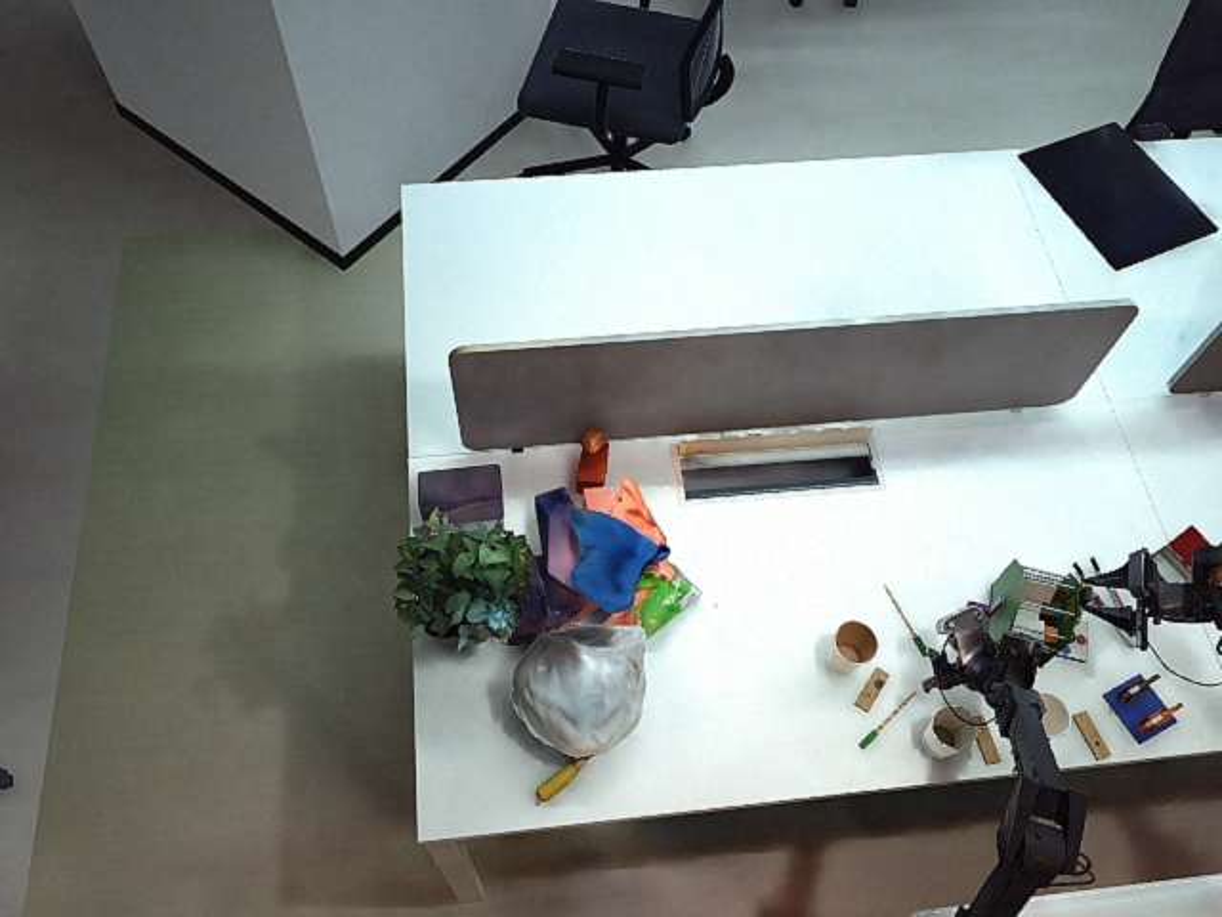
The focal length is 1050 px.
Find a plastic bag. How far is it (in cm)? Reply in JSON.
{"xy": [554, 698], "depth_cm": 163.4}
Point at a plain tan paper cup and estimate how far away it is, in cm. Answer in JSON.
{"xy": [848, 637], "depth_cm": 181.1}
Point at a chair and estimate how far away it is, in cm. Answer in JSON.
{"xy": [648, 62], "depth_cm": 298.1}
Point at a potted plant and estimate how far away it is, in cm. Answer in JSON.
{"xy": [463, 583], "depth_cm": 163.4}
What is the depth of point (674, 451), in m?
2.030
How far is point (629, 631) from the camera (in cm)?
169.9
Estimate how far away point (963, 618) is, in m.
1.671
